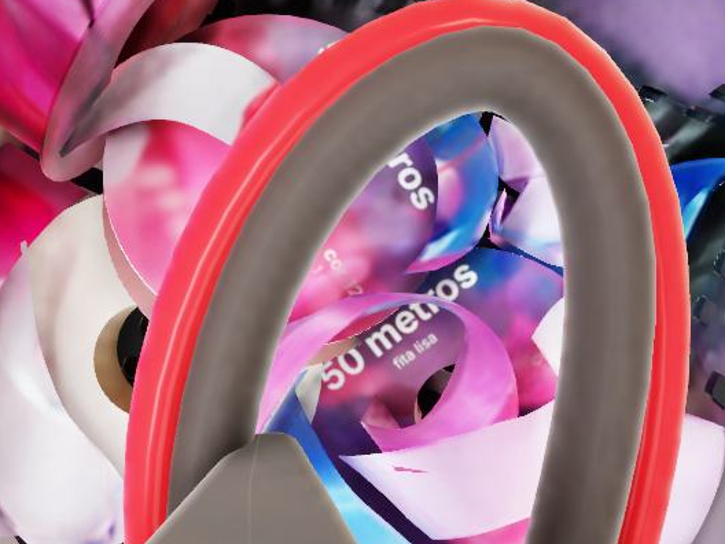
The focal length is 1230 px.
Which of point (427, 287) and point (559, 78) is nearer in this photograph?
point (559, 78)

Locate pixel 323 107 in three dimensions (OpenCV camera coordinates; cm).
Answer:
(-0.3, -1.2, 9.2)

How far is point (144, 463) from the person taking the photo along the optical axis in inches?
3.73

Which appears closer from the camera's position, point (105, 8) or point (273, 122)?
point (273, 122)

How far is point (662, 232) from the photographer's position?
0.093 meters

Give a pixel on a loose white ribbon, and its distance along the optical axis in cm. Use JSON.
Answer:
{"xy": [45, 447], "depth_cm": 37.7}

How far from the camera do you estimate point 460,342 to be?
39.1 centimetres

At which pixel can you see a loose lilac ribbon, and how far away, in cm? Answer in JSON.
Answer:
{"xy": [492, 452], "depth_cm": 36.5}

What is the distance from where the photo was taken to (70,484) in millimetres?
385

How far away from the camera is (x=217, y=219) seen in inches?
3.66

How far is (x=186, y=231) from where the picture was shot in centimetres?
9.6

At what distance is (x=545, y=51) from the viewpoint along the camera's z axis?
90 millimetres

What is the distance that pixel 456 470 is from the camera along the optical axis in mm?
367

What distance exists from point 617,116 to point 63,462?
0.318 m

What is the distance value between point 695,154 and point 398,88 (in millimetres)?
337

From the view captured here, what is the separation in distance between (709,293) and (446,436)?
103 mm

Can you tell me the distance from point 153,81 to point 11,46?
0.043 m

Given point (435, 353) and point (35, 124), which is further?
point (435, 353)

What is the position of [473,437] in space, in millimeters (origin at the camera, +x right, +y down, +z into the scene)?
(33, 49, 364)
